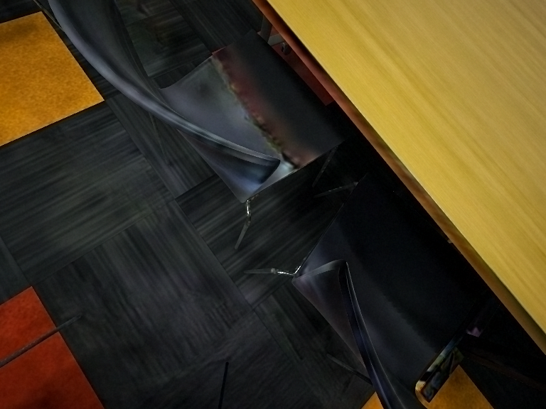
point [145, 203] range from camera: 97.0 cm
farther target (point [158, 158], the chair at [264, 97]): Point [158, 158]
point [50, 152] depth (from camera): 95.6 cm
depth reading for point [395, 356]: 55.4 cm
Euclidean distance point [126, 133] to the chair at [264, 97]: 75.8 cm
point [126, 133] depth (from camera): 103.0 cm
